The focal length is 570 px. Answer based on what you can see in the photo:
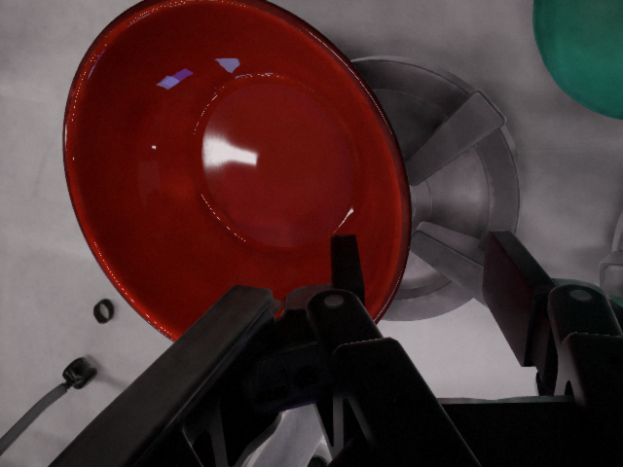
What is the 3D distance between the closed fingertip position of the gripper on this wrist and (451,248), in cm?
9.0

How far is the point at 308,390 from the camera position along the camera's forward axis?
0.403 feet

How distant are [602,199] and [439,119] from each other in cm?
7.8

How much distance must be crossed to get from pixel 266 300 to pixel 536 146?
0.18 meters

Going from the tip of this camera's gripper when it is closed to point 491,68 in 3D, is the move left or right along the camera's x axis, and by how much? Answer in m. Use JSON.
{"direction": "right", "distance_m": 0.045}

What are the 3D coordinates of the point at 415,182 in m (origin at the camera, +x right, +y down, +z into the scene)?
(0.045, -0.022, 0.250)

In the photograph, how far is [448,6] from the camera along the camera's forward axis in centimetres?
24.3

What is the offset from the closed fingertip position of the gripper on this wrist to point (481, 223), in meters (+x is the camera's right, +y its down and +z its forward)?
(0.048, -0.013, 0.098)

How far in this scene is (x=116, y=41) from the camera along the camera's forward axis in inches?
8.80

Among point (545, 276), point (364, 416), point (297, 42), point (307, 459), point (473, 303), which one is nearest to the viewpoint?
point (364, 416)

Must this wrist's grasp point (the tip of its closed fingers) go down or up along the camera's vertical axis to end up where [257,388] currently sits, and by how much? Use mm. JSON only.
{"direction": "down", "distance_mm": 24}

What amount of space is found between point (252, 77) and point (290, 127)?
0.03 m

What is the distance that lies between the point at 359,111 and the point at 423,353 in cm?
14.5

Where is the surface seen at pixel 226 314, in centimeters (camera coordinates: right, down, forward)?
(-1.7, 1.6, 11.2)

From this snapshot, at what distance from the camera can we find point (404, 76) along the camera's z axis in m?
0.25

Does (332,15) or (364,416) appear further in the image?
(332,15)

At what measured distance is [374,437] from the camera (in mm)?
82

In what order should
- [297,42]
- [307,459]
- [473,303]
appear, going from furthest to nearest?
[307,459], [473,303], [297,42]

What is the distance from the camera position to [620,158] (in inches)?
9.36

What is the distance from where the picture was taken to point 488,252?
165 millimetres

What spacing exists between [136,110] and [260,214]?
7.6 cm

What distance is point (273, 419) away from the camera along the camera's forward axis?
12.2 centimetres

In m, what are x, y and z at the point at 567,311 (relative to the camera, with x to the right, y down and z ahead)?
(0.052, 0.016, 0.116)

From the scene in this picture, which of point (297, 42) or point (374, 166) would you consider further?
point (374, 166)

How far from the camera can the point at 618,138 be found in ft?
0.77

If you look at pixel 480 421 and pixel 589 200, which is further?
pixel 589 200

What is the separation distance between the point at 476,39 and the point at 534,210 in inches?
3.15
